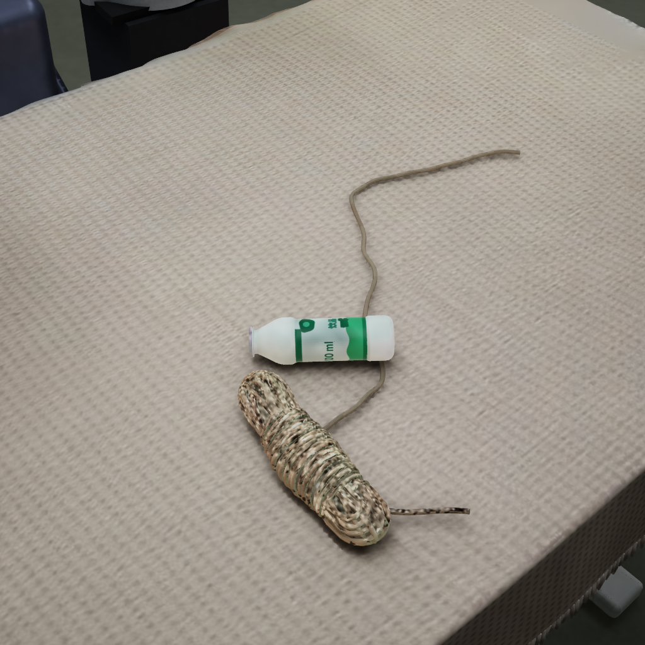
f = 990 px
[request] Estimate depth: the thin cord at (422,171).
1: 47.4 cm 2: 98.0 cm
[reply] 2
[request] How far off is the camouflage rope at (296,465) from whoever took this picture?
1: 67.5 cm 2: 110.3 cm
[reply] 1
[request] Would you say the spot at (480,436) is behind the spot at (581,155), depth-wise, from the camera's view?
1: No 2: Yes
[reply] 1
[request] Need depth of the spot at (142,591) from the camera.
1: 14.5 cm 2: 30.6 cm 3: 64.5 cm
[reply] 3
[request] How far is the spot at (359,481) from me, looking through this camera?
1: 31.6 cm 2: 297.9 cm 3: 66.8 cm 4: 141.0 cm
[reply] 3
[request] What's the 3D distance the camouflage rope at (296,465) to the thin cord at (422,171)?
1: 41.0 cm 2: 89.2 cm
[reply] 1
[request] Depth estimate for the spot at (265,240), please.
1: 90.1 cm 2: 62.5 cm
[reply] 1
